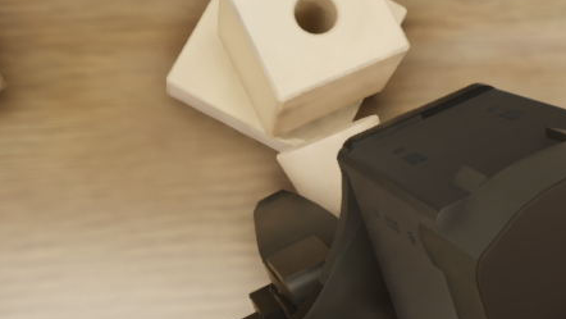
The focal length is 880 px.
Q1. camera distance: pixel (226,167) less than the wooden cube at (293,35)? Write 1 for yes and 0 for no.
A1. 0

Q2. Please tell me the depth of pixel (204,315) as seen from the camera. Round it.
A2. It's 21 cm away.

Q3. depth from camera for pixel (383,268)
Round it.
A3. It's 14 cm away.

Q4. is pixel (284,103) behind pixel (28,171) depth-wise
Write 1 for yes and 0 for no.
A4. 0

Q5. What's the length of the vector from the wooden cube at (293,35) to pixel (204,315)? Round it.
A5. It's about 7 cm.

